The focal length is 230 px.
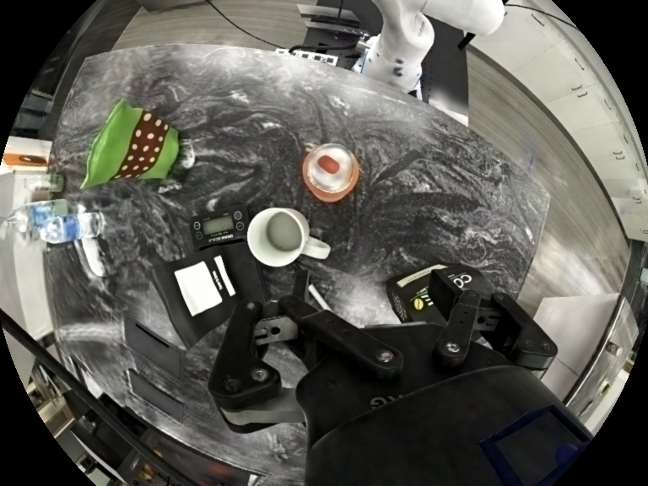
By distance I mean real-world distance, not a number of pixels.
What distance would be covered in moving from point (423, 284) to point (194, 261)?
35.5 cm

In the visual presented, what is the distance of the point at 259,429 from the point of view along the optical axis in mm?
63

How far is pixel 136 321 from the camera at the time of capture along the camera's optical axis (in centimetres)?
44.4

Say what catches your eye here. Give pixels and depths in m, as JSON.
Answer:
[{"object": "black packet", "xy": [181, 286], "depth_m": 0.289}, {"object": "green snack bag", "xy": [139, 131], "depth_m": 0.265}, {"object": "water bottle", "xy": [91, 224], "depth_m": 0.376}, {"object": "orange can", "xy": [339, 165], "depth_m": 0.235}, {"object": "white mug", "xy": [278, 232], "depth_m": 0.396}]

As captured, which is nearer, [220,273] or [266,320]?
[266,320]

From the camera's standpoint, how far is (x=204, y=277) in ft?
1.08

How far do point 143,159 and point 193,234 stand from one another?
0.17 m

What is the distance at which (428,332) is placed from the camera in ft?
0.28

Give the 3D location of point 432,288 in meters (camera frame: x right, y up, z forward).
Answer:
(0.077, -0.033, 0.149)

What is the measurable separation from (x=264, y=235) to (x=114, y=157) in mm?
298

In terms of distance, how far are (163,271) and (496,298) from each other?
1.207 ft

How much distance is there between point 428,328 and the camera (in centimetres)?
8.9

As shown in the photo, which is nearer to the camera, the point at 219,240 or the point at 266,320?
the point at 266,320

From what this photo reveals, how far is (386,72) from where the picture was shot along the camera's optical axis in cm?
41.0

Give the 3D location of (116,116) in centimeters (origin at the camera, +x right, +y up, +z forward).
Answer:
(-29.9, 18.2, 19.6)

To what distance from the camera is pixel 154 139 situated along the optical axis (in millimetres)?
302

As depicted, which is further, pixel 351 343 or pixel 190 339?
pixel 190 339

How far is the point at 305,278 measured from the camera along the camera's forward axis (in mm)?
139
